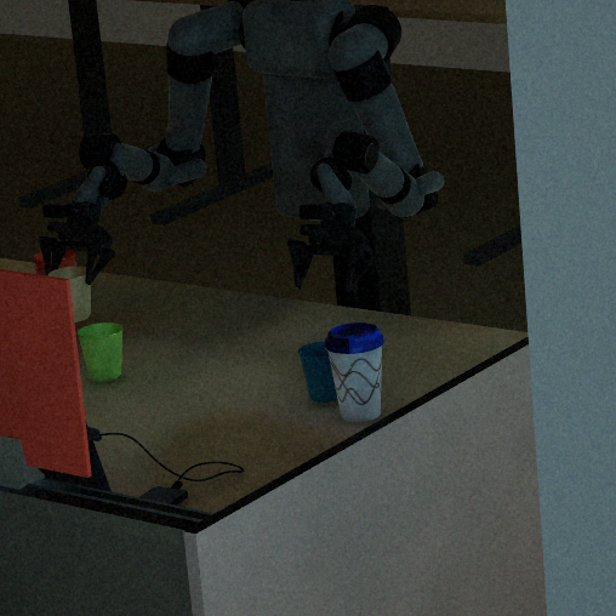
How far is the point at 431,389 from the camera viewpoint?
4278mm

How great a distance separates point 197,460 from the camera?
13.361ft

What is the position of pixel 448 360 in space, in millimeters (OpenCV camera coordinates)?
(236, 89, 4405)

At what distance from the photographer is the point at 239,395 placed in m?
4.332

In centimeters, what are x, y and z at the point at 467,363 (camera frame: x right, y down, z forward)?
(26.8, 9.3, 438.5)

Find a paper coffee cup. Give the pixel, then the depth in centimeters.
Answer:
[364,406], 415.7 centimeters

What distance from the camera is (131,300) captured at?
488.0 cm

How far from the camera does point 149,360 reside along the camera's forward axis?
4542mm

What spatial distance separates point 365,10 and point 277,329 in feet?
1.926

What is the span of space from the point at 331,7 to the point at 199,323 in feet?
2.016

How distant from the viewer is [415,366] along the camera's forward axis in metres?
4.391

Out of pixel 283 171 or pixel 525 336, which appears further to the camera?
pixel 283 171

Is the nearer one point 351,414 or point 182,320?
point 351,414

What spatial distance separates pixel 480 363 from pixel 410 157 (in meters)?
0.518

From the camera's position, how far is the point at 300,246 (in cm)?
430.0

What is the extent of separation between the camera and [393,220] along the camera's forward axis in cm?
494.2

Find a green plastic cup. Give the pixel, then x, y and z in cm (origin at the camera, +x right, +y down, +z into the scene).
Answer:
(104, 348), at (-34.4, 6.9, 442.6)

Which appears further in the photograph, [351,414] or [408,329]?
[408,329]
